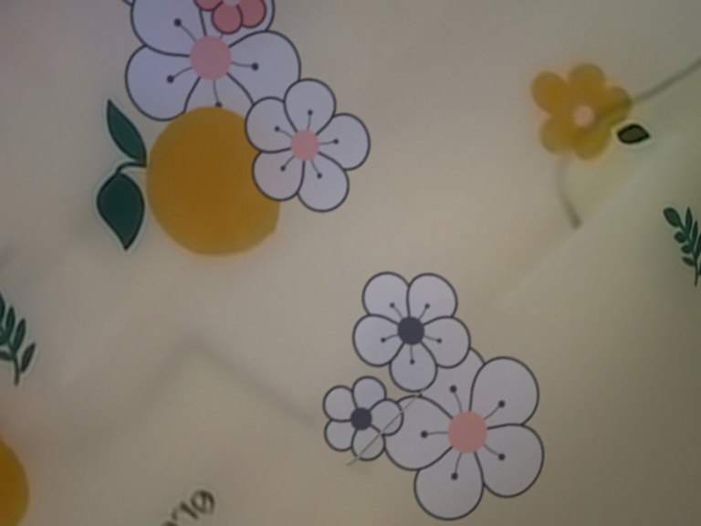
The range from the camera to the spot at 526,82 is 0.961 meters.
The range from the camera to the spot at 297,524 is 0.911 meters.
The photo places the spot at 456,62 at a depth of 0.947 meters.
